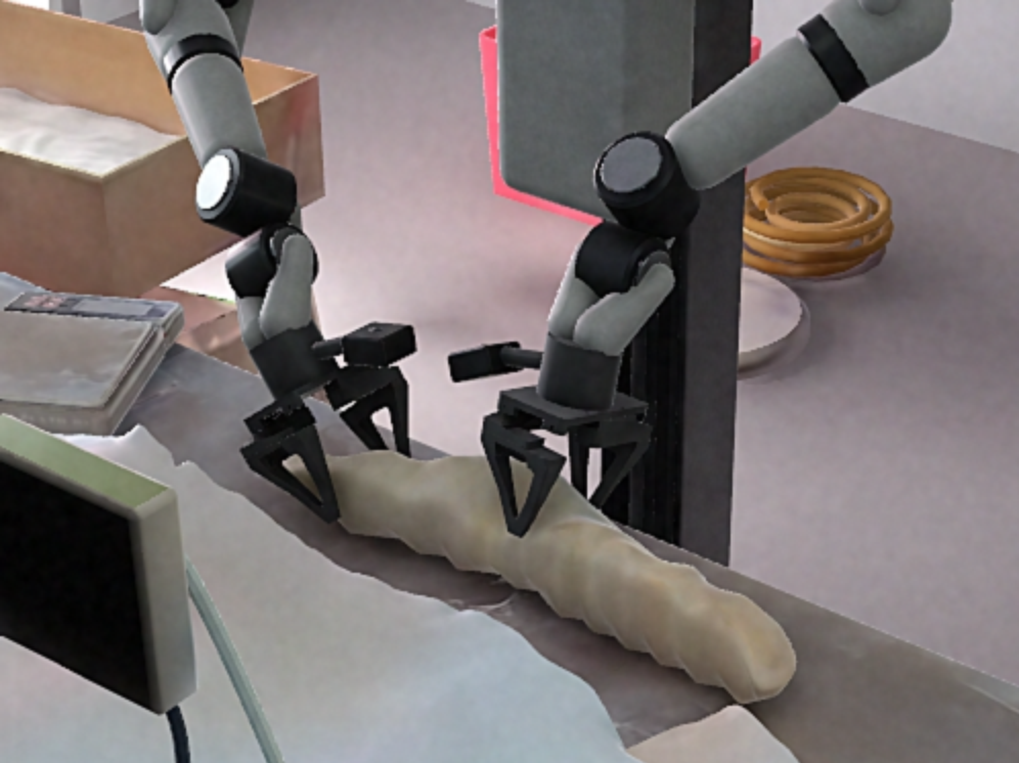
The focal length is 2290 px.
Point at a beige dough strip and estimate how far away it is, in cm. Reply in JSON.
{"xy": [404, 504], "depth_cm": 172.0}
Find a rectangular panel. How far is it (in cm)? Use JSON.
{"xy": [107, 606], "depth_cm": 78.2}
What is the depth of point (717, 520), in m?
2.411
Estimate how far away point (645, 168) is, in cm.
162.5
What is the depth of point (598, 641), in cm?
167.1
